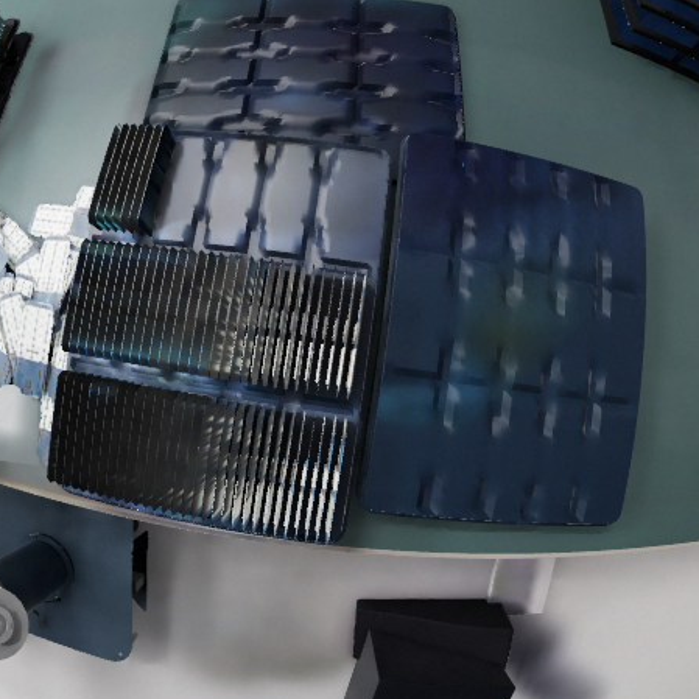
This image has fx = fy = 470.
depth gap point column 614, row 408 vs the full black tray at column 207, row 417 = 0.068 m
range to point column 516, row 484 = 0.490 m
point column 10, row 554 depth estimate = 0.857 m
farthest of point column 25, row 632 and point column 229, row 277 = Point column 229, row 277
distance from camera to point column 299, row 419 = 0.470 m
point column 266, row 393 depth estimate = 0.475 m
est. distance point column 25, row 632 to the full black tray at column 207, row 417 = 0.263 m
